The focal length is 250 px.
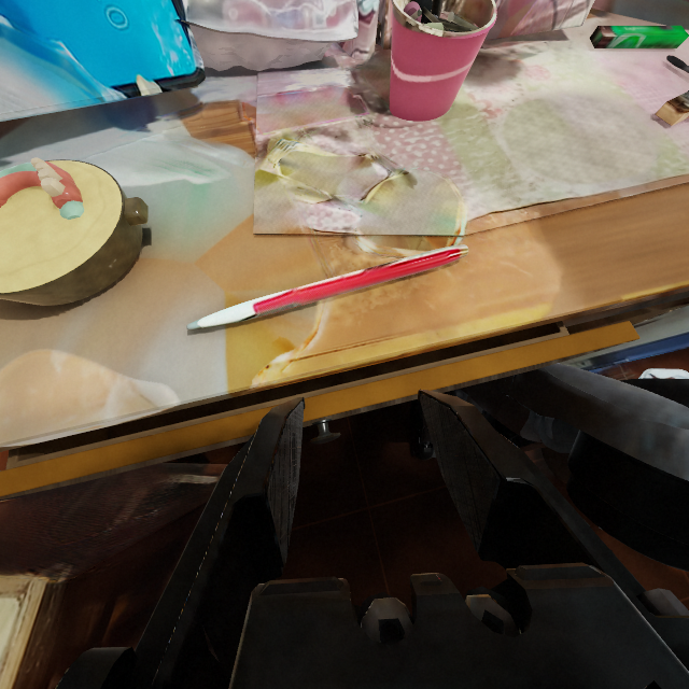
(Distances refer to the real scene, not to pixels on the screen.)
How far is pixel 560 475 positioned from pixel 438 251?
3.215 ft

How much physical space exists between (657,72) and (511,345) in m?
0.279

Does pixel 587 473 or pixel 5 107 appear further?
pixel 587 473

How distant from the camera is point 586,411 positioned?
225 millimetres

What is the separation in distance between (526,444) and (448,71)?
82.6cm

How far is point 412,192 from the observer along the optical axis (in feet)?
0.548

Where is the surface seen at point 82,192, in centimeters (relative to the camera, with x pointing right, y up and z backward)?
(-14.2, 8.3, -13.4)

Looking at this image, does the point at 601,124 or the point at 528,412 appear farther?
the point at 528,412

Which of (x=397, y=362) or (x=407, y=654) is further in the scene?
(x=397, y=362)

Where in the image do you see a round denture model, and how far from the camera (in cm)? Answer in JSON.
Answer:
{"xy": [48, 253], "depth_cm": 12.2}

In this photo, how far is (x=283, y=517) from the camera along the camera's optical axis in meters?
0.063

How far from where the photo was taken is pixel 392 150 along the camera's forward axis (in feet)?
0.589

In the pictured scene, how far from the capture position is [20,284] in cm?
11.8

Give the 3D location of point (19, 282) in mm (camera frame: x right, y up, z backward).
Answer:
(-154, 29, -118)

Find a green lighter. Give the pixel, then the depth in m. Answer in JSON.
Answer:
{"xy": [660, 36], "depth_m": 0.213}

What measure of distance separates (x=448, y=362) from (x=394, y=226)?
0.096 metres

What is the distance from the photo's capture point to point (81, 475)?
0.427 feet

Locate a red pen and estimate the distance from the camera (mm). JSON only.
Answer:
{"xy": [322, 287], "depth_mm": 135}

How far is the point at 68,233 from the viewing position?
4.95 inches

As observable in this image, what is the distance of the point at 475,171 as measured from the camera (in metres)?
0.173
